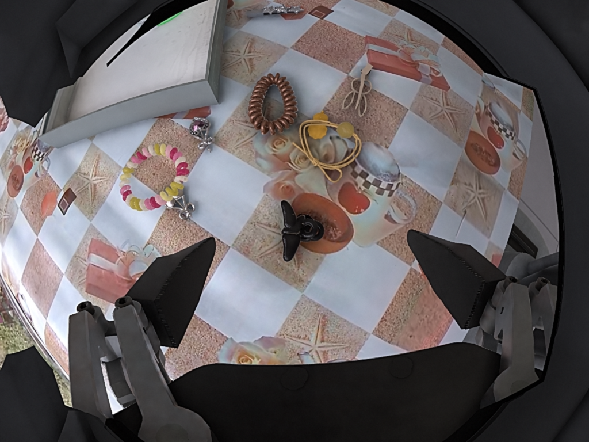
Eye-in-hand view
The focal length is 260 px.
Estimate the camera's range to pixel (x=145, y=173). 210 millimeters, roughly.
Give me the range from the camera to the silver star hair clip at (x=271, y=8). Looks like 225 millimeters.
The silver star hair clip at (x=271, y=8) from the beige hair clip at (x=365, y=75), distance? About 138 millimeters, straight-line.
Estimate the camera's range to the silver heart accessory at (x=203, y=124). About 209 millimeters.
